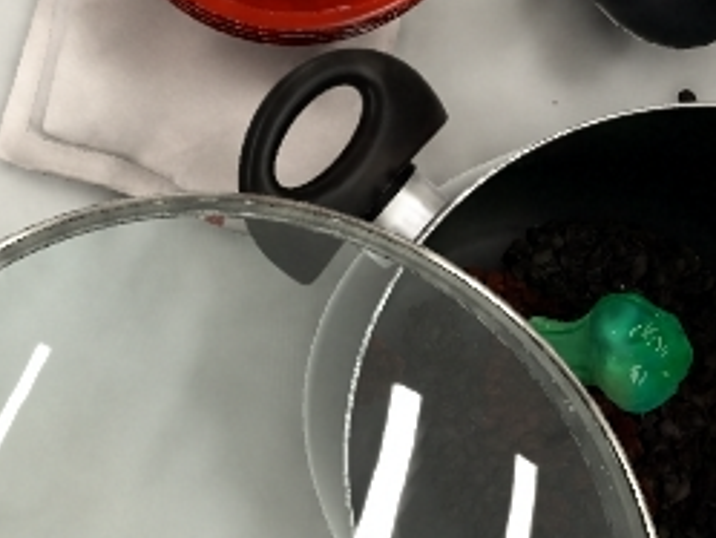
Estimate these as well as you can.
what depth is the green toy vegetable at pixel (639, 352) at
30.5 cm

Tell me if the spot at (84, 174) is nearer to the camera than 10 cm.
nope

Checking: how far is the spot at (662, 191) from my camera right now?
35.4 cm

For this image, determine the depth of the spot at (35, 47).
27.7 cm

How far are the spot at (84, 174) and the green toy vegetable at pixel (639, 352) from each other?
25.5 cm

